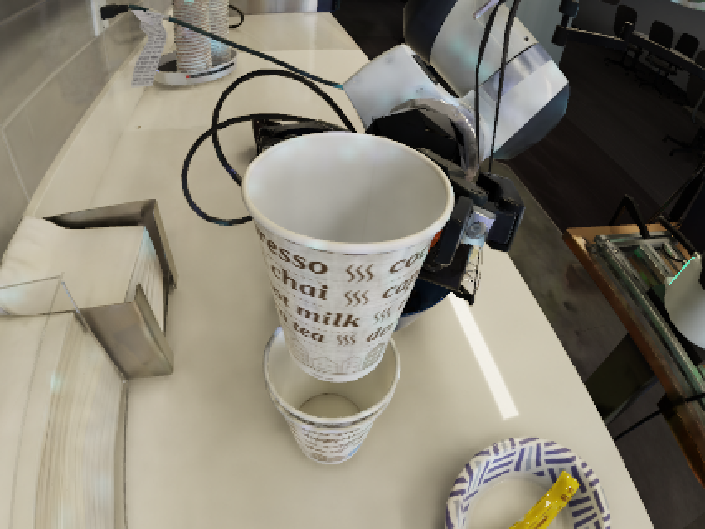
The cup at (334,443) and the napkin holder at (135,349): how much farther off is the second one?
approximately 6.8 centimetres
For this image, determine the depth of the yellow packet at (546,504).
approximately 27.8 centimetres
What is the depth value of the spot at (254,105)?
approximately 81.7 centimetres
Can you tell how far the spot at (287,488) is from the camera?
approximately 31.5 centimetres
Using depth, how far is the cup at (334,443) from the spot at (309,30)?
approximately 139.6 centimetres
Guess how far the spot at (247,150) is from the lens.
approximately 68.4 centimetres
